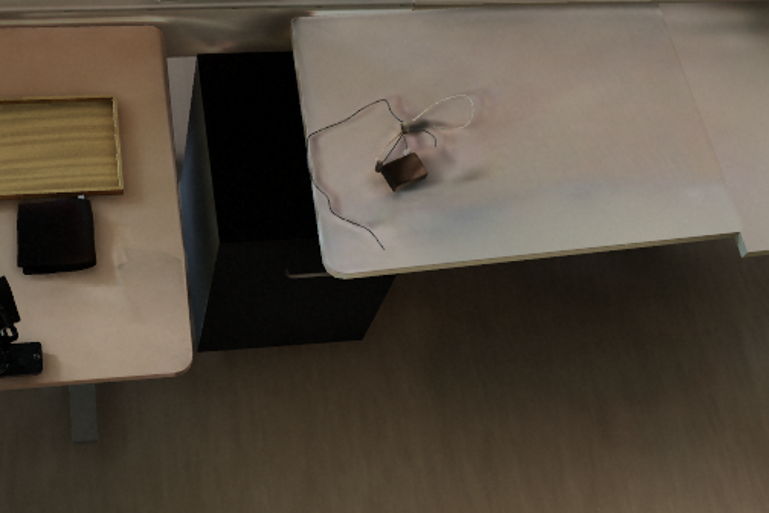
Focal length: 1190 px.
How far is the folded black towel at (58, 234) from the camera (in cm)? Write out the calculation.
Actual span ~ 16.7 cm
Opposite edges: (16, 239), (94, 231)
Span in pixels = sqrt((94 - 16)**2 + (239 - 231)**2) = 78 px
Distance from the camera = focal length * actual span / span in pixels = 1190 * 16.7 / 78 = 254.8 cm
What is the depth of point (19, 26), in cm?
286.2
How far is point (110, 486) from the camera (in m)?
3.117
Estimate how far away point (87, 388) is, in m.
3.192
